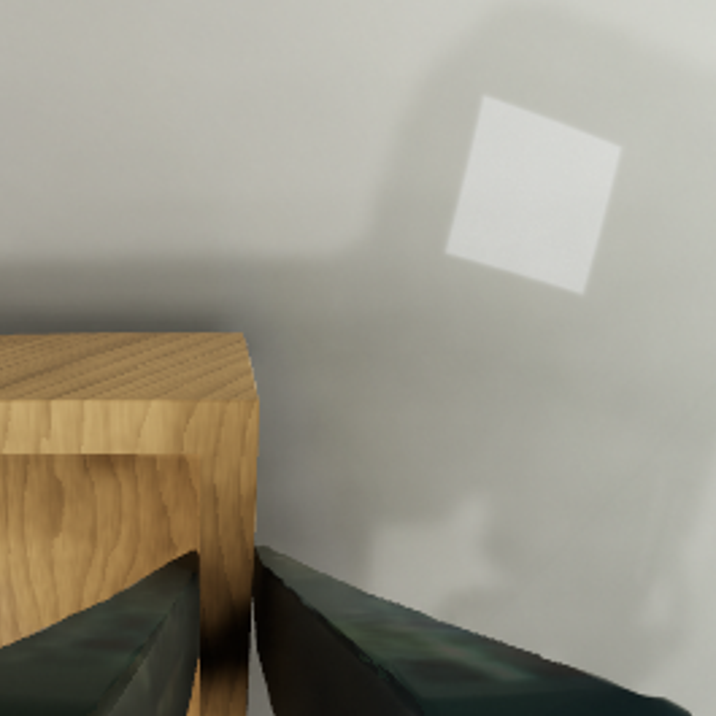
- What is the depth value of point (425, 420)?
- Point (425, 420) is at a depth of 165mm.
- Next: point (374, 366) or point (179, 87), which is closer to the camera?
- Of point (374, 366) and point (179, 87), the one in front from the camera's view is point (179, 87).
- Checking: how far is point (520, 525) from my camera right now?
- From the viewpoint of this photo, point (520, 525) is 178mm away.
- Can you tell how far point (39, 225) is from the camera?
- The camera sees point (39, 225) at a depth of 138mm.
